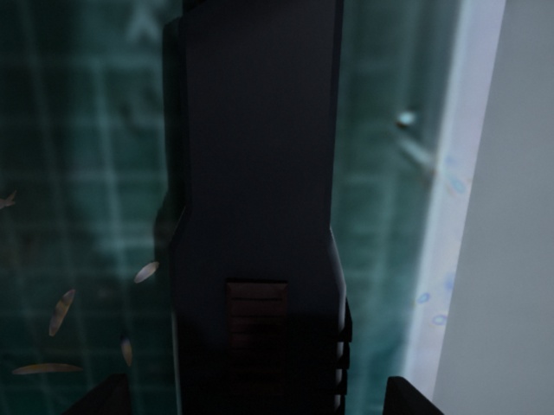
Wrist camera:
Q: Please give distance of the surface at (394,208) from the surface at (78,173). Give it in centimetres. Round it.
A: 7
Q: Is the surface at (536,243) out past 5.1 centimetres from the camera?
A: yes
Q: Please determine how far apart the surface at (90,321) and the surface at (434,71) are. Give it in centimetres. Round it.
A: 10
